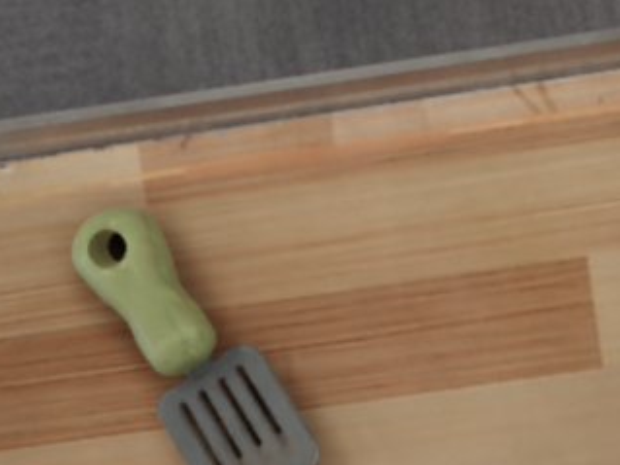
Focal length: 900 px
Operator: Give me the range from the camera to the point at (x=459, y=24). (Unit: inches)
Robot: 33.5
Operator: please estimate depth for the point at (x=428, y=374)
(Unit: inches)
Robot: 9.5
Operator: Is distance camera to the point at (x=308, y=156) smaller than 19 inches?
Robot: yes
Operator: The point at (x=494, y=364) — depth? (Unit: inches)
Robot: 9.5
Operator: Is the gap between the camera and the point at (x=558, y=399) smaller than 4 inches?
Robot: no
Operator: Give the depth of the point at (x=82, y=318) relative to the camera. (Unit: inches)
Robot: 10.1
